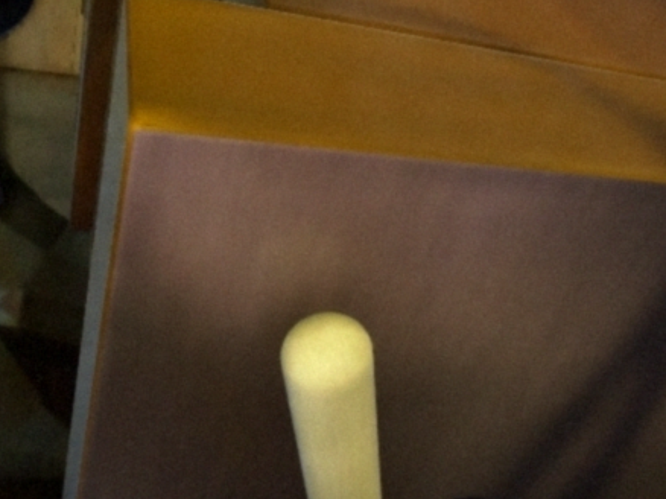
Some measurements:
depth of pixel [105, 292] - 3.5 inches
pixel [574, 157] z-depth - 3.7 inches
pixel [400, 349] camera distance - 4.3 inches
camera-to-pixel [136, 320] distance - 3.6 inches
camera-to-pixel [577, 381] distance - 5.0 inches
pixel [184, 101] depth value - 3.1 inches
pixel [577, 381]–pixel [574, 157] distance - 1.9 inches
